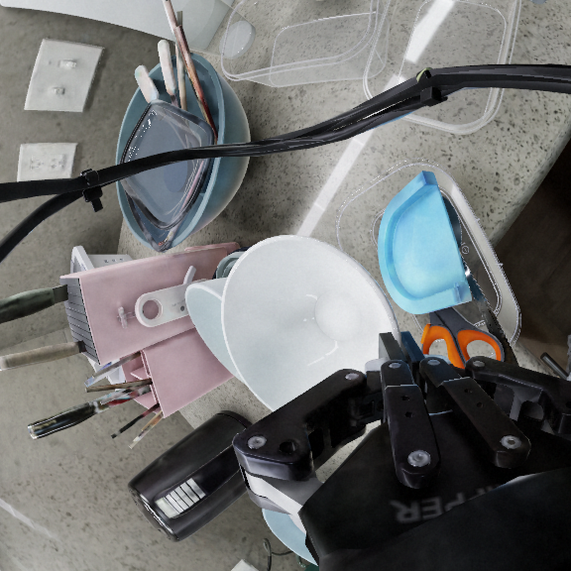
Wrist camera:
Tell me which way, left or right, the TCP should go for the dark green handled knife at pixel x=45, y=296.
left
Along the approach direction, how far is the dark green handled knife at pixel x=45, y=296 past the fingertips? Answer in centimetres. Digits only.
8
